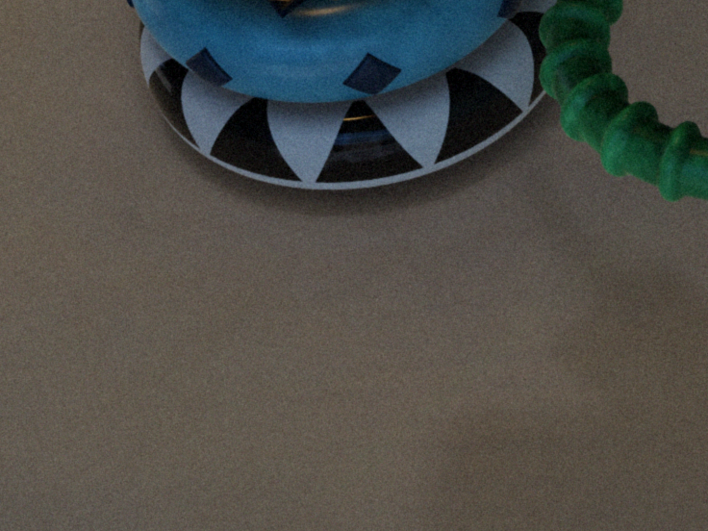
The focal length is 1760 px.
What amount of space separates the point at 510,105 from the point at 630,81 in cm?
3.7

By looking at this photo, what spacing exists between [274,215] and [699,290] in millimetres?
99

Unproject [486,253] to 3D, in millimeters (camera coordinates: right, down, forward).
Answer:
(29, -3, 389)

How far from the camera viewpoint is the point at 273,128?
0.389 meters

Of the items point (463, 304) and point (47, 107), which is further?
point (47, 107)

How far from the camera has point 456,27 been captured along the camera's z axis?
375 millimetres

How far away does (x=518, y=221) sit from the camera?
393 mm

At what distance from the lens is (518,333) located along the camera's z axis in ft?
1.226

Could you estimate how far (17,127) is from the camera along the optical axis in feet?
1.437

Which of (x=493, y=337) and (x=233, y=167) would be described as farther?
(x=233, y=167)

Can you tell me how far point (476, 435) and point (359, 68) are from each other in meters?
0.081

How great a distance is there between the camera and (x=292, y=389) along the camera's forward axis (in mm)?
374

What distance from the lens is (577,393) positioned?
1.187ft

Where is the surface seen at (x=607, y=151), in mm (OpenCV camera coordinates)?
(36, -16, 249)

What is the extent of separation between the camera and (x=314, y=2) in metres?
0.371

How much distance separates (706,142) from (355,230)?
163 millimetres

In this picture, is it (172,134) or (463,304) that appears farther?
(172,134)
